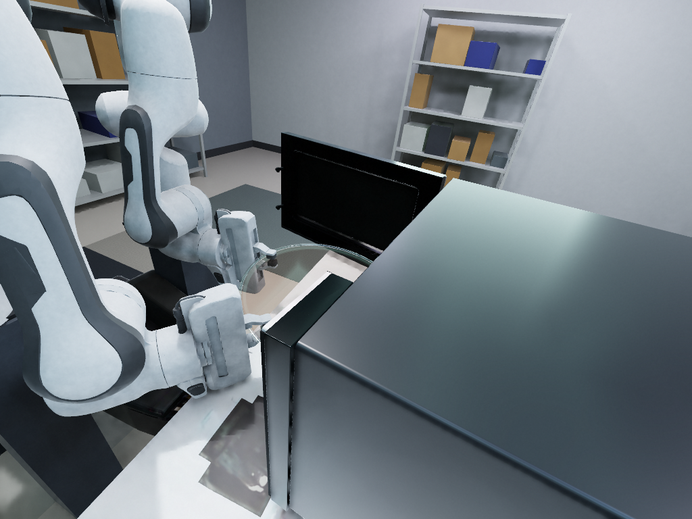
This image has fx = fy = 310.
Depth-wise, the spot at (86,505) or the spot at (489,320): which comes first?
The spot at (489,320)
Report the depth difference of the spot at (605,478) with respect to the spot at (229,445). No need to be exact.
-30 cm
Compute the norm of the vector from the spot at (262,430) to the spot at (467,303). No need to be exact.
39 cm
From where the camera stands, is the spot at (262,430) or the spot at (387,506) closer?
The spot at (387,506)
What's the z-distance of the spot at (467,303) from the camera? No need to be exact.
29 cm
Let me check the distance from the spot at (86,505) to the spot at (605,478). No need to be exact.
134 cm
